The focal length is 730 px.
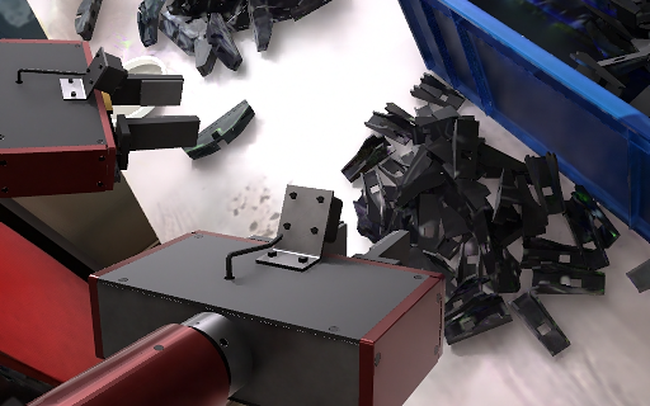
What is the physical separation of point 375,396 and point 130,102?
443 mm

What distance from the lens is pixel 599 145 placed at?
45.5 centimetres

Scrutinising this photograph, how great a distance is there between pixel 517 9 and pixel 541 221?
15.7 cm

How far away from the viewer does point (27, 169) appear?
1.758 ft

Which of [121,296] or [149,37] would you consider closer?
[121,296]

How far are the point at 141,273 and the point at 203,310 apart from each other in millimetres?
50

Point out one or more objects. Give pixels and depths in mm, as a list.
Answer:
- black bracket [578,237]: 499 mm

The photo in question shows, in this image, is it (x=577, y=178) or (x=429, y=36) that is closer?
(x=577, y=178)

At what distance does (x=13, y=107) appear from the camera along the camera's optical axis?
0.558m

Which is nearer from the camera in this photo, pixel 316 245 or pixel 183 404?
pixel 183 404

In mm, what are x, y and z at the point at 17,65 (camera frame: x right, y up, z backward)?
(-250, 112, -596)

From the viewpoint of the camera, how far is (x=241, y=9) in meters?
0.751

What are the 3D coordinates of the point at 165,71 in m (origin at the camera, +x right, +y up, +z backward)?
(-0.165, 0.136, -0.758)

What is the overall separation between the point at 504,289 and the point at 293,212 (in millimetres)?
190

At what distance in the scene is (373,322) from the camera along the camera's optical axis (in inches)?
11.66

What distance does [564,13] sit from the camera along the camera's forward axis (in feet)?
1.673

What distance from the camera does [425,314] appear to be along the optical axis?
12.96 inches

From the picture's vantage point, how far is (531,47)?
437mm
